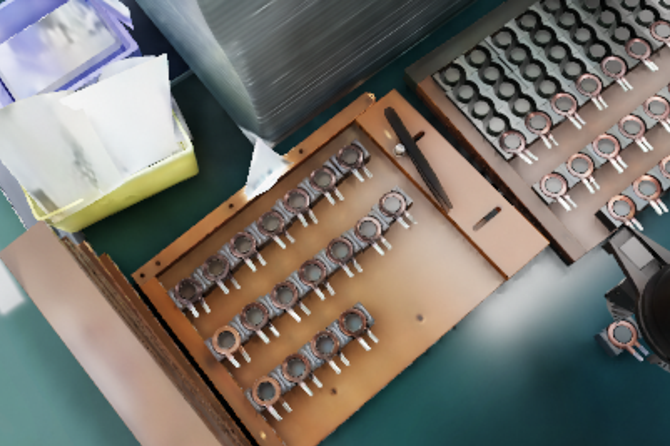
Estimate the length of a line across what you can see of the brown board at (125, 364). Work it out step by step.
Physical size ≈ 4.7 cm
Edge pixels: (98, 387), (146, 349)
Size in the image = sqrt((146 - 98)^2 + (387 - 349)^2) = 61 px
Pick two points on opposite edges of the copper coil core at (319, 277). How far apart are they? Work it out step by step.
Physical size ≈ 3.3 cm
Edge pixels: (304, 290), (332, 267)
Size in the image = sqrt((332 - 304)^2 + (290 - 267)^2) = 36 px
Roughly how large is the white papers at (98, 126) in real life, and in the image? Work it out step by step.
Physical size ≈ 16.1 cm
Edge pixels: (13, 173), (169, 88)
Size in the image = sqrt((169 - 13)^2 + (173 - 88)^2) = 178 px
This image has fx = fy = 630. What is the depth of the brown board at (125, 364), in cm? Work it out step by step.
Depth = focal length * physical size / size in the image = 630 * 4.7 / 61 = 48.5 cm
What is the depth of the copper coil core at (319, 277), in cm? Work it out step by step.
Depth = focal length * physical size / size in the image = 630 * 3.3 / 36 = 57.8 cm
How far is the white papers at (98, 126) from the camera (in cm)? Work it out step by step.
Depth = focal length * physical size / size in the image = 630 * 16.1 / 178 = 57.0 cm
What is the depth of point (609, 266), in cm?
58.6
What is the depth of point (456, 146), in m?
0.630
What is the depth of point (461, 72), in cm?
63.5
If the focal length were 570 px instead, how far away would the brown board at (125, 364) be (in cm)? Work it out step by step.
Depth = focal length * physical size / size in the image = 570 * 4.7 / 61 = 43.9 cm
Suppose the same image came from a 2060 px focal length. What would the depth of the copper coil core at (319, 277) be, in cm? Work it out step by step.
Depth = focal length * physical size / size in the image = 2060 * 3.3 / 36 = 188.8 cm
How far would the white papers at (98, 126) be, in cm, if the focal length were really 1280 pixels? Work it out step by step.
Depth = focal length * physical size / size in the image = 1280 * 16.1 / 178 = 115.8 cm
